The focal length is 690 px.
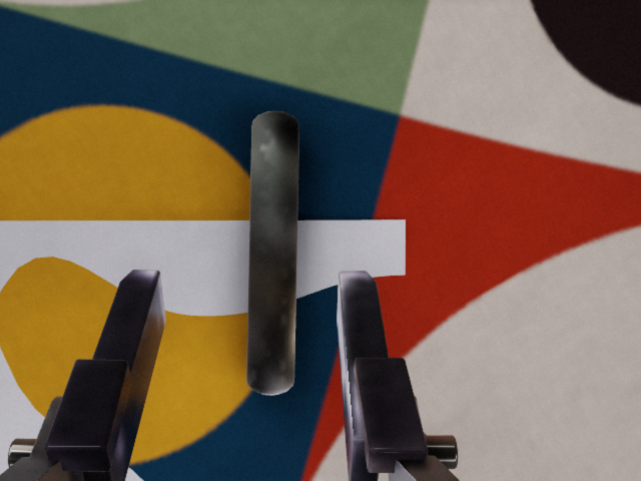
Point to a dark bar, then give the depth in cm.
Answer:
(270, 353), 21.6 cm

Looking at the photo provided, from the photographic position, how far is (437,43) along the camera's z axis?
23.6cm

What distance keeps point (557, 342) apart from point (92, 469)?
0.165 m

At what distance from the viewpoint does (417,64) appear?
236 mm

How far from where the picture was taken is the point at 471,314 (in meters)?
0.236

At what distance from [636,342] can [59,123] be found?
209 millimetres

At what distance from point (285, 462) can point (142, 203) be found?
10.1cm

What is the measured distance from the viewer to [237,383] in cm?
23.6

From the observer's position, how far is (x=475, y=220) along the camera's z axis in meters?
0.236

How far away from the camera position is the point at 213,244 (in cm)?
23.3

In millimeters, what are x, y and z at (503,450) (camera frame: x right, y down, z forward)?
(61, 71, 235)

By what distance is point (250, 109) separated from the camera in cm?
23.5

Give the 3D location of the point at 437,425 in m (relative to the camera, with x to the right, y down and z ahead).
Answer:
(0.039, 0.062, 0.235)

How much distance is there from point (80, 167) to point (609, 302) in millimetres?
185

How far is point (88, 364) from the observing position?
13.9cm
